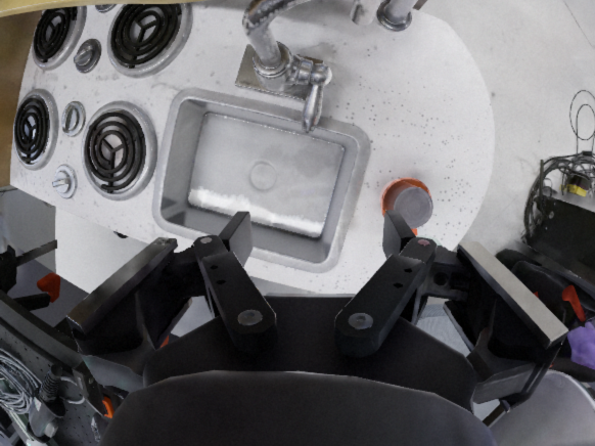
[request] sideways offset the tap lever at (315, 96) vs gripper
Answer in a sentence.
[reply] With respect to the gripper tips, the lateral displacement of the tap lever at (315, 96) is 0.7cm to the left.
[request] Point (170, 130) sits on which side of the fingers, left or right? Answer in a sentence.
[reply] Relative to the gripper, point (170, 130) is on the left.
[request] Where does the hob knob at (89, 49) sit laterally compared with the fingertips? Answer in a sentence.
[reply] The lateral move that lines the hand up with the hob knob at (89, 49) is 32.5cm to the left.
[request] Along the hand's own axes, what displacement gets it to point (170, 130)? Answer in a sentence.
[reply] The TCP reaches point (170, 130) after a tool-frame translation of 18.9cm to the left, 4.5cm up and 18.9cm forward.
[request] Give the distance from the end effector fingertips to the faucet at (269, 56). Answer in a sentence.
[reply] The faucet at (269, 56) sits 15.1cm from the gripper's fingertips.
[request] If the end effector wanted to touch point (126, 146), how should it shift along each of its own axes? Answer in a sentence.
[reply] The three-part move needed to put the fingertips on point (126, 146) is 24.8cm to the left, 3.1cm up and 16.9cm forward.
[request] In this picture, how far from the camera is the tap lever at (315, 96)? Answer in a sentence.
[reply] Looking through the camera, the tap lever at (315, 96) is about 29.3cm away.
